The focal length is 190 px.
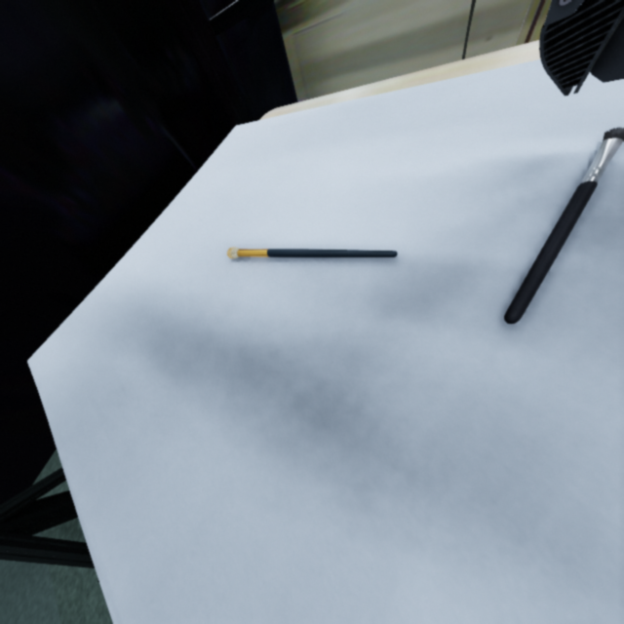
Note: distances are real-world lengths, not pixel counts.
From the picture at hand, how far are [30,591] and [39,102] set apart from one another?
192.1cm

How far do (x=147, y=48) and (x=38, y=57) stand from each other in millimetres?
484

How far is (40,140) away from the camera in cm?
70.4

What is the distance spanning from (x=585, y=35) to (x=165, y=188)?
1440 mm

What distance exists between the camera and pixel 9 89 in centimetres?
63.5

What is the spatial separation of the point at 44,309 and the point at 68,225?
1.352 ft

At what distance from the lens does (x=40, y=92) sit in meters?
0.68

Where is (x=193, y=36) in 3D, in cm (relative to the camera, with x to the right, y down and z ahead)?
(-48.1, -111.7, 76.3)

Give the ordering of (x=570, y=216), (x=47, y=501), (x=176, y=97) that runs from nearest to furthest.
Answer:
(x=570, y=216) < (x=47, y=501) < (x=176, y=97)

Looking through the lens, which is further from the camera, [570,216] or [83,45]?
[83,45]

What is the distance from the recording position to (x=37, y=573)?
2.615 ft

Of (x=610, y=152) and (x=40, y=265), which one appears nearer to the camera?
(x=610, y=152)

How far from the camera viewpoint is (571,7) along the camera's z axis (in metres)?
0.08

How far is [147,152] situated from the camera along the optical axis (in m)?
0.94

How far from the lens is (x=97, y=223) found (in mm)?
907

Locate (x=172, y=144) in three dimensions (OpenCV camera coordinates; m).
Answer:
(-0.751, -0.898, 1.010)

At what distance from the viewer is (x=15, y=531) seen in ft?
2.22
